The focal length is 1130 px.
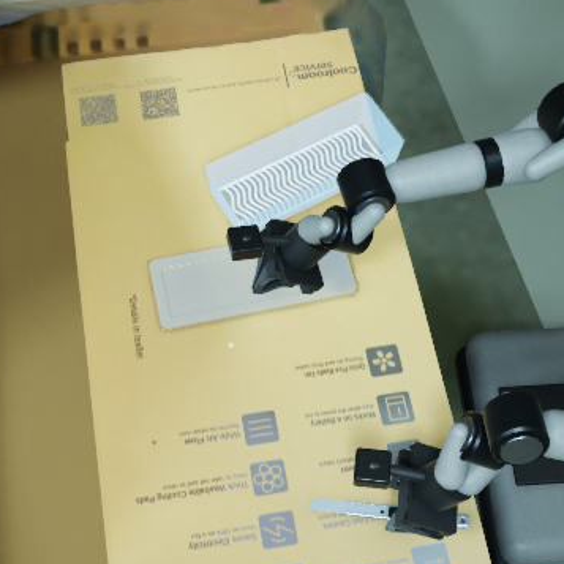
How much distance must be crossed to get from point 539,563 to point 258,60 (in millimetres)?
1036

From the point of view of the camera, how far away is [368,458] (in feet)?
4.351

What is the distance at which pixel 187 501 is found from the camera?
145.8 cm

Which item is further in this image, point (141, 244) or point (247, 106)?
point (247, 106)

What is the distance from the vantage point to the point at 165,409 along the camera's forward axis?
1520 millimetres

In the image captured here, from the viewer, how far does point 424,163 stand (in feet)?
4.676

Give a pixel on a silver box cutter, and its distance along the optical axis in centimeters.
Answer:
(340, 507), 145.6 centimeters

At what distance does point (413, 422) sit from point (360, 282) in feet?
0.732

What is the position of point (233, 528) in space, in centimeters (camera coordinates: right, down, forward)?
(-6.2, 31.3, 144.2)

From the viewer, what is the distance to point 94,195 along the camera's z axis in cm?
168.5

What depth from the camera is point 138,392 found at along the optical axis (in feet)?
5.023

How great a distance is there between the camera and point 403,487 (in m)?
1.365

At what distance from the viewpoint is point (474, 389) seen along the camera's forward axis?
88.37 inches

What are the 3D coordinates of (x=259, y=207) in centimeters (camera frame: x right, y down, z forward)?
(-3.3, -10.9, 167.0)

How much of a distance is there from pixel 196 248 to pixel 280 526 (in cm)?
42.8

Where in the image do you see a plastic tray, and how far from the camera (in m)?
[345,112], 1.720 m

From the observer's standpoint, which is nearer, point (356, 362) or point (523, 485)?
point (356, 362)

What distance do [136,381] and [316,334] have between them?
0.257 metres

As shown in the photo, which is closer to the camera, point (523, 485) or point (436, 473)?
point (436, 473)
